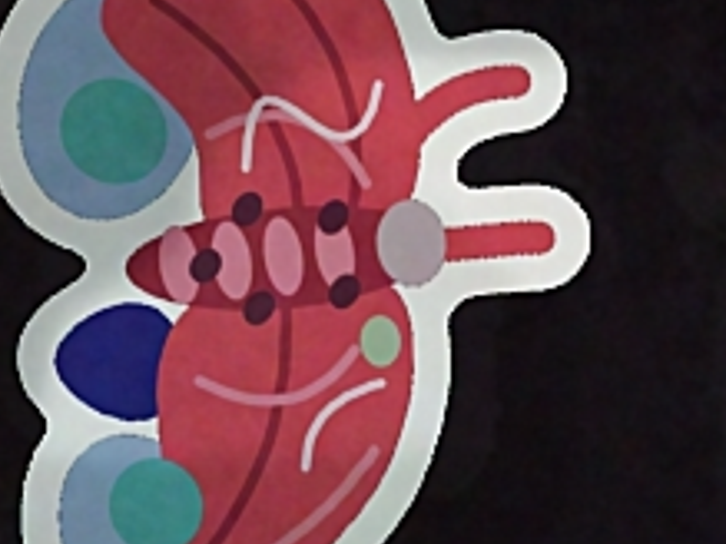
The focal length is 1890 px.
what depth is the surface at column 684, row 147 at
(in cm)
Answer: About 11.4 centimeters.
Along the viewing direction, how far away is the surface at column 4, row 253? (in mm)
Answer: The camera is 108 millimeters from the surface at column 4, row 253.
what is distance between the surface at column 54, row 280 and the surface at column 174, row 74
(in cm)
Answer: Around 1.4 centimeters, point to point.
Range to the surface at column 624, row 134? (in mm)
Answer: Maybe 114 millimeters.
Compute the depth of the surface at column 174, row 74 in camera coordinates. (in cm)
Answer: Close to 11.1 centimeters.
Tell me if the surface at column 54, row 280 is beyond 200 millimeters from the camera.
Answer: Nope
